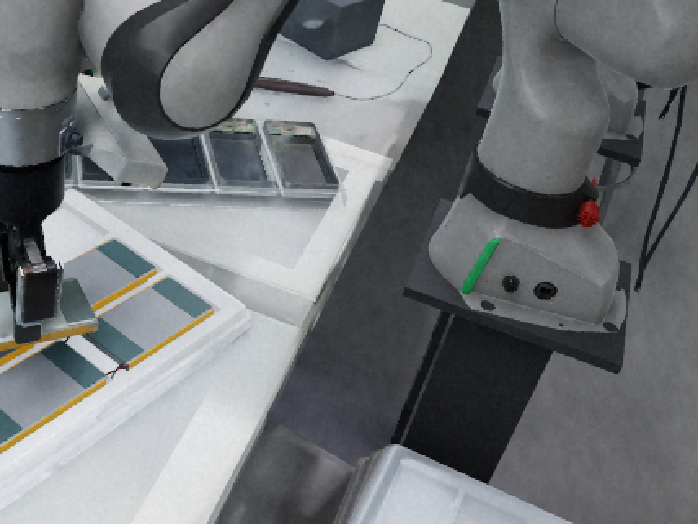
Now find how far pixel column 356, row 255 is from the clear plastic tray located at column 302, row 196. Use millimetres.
1261
Please report the distance between the lens and the clear plastic tray located at column 302, row 196. Use millimetres.
1173
please estimate depth for pixel column 356, row 255
Use millimetres.
2431
Work out how far pixel column 75, row 258 is from the camera's viewpoint. Use millimetres.
971
In this picture, how far from the camera is pixel column 553, row 82 in millimetres?
1000
Which of these two is further from the camera: pixel column 402, row 198, pixel column 291, row 500?
pixel column 402, row 198
I'd like to know the distance between pixel column 527, row 350 and pixel column 75, row 258. Use millimetres.
499
Could you check which is nearer to the camera, pixel column 527, row 350 or pixel column 687, row 513?
pixel column 527, row 350
